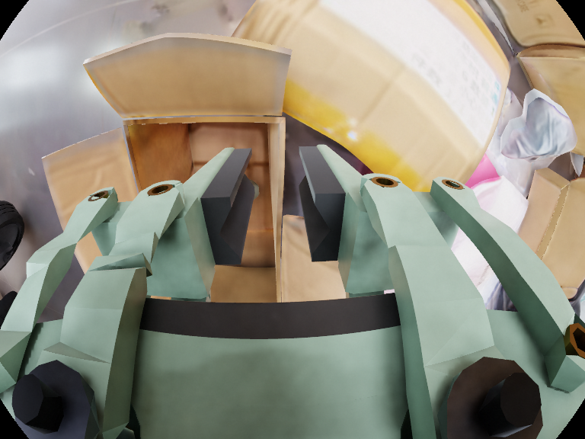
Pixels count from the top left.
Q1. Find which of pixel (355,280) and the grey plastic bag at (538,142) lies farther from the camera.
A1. the grey plastic bag at (538,142)

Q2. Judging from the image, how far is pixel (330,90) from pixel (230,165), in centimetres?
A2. around 6.3 cm

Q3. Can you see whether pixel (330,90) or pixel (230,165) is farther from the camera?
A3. pixel (330,90)

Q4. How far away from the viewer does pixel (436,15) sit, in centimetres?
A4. around 8.9 cm

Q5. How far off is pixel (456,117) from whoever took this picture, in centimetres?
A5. around 10.1 cm

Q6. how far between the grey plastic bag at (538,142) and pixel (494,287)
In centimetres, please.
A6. around 34.9 cm

